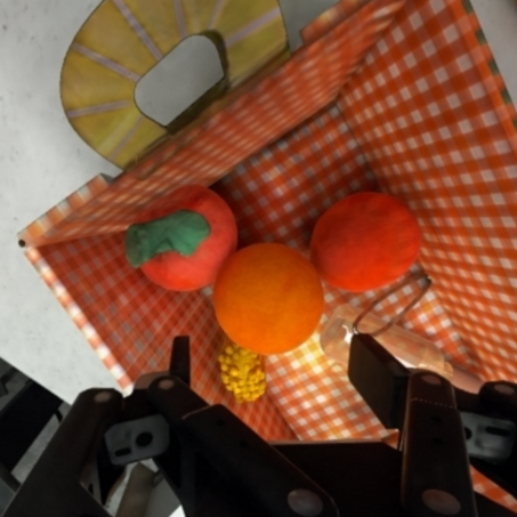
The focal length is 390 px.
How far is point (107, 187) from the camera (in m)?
0.154
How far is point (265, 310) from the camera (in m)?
0.189
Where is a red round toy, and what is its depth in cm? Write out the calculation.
Pixel: (357, 240)
Opposite edges: (365, 191), (365, 291)
Size in pixels = 291 − 191 = 100 px
True size ≈ 5.2 cm
Distance from the camera = focal length × true size / size in pixels = 390 × 5.2 / 100 = 20.3 cm
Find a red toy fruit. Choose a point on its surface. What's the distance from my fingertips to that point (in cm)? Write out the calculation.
Where the fingertips would meet: pixel (266, 348), depth ≈ 17.4 cm
Red toy fruit: pixel (194, 217), depth ≈ 19.0 cm
Forward = object depth − fingertip depth = 19.0 − 17.4 = 1.6 cm
Right of the fingertips ≈ -3.2 cm
Down from the fingertips ≈ -6.1 cm
Total distance = √(forward² + right² + down²) = √(1.6² + (-3.2)² + (-6.1)²) = 7.1 cm
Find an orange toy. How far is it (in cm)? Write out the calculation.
Pixel: (268, 276)
Opposite edges: (212, 299), (323, 299)
Size in pixels = 323 − 212 = 111 px
True size ≈ 5.6 cm
Distance from the camera = focal length × true size / size in pixels = 390 × 5.6 / 111 = 19.7 cm
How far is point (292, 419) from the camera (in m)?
0.285
